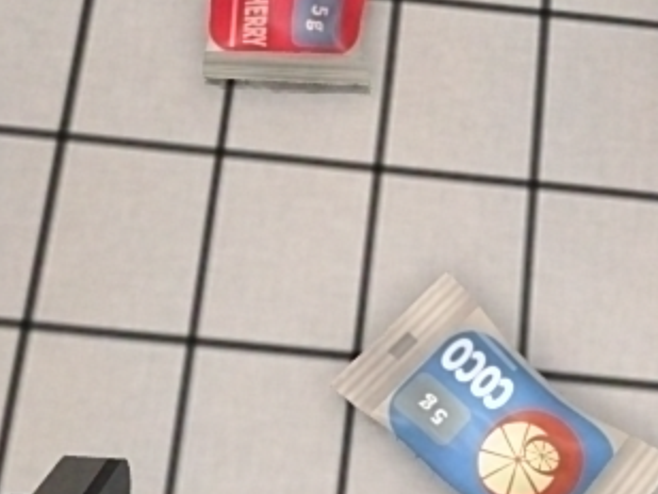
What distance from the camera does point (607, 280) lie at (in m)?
0.307

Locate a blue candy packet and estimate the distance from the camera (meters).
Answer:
(418, 377), 0.295 meters

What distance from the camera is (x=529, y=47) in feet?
1.067

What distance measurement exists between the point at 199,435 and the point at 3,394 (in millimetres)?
45

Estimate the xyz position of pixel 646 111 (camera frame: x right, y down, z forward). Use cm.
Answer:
(8.0, -3.4, 32.0)

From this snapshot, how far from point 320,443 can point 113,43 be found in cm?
11.2

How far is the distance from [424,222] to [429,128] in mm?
24

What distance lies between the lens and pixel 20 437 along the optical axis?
299mm

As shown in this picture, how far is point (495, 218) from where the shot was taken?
1.023 feet

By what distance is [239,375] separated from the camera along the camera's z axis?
0.302 metres

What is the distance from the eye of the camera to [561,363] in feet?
0.988

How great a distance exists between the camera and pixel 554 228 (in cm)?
31.1

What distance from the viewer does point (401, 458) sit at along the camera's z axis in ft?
0.969

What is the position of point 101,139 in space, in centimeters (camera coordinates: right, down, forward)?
(-5.4, -2.6, 31.9)
